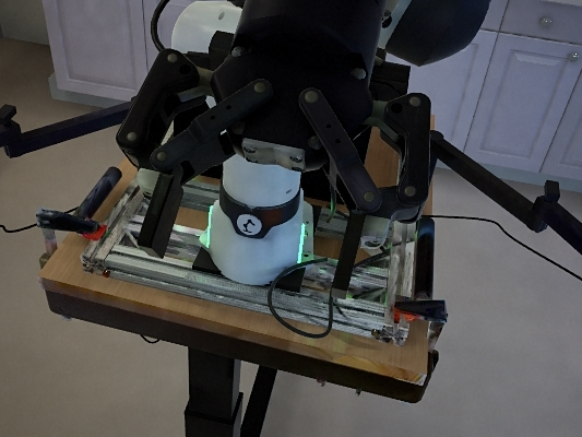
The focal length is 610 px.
Operator: Which is the more faraway one, the spot at (322, 288) or the spot at (162, 84)?
Robot: The spot at (322, 288).
Operator: What's the depth to the spot at (257, 244)?
Robot: 882 millimetres.
Operator: What's the z-distance of the spot at (76, 351) from the camera?
Robot: 1899 millimetres.
Operator: How far away from the viewer does the spot at (122, 148) sit?
Robot: 298 millimetres.
Operator: Judging from the image, how far is the spot at (310, 300) from the spot at (122, 148)?
Robot: 647 millimetres.
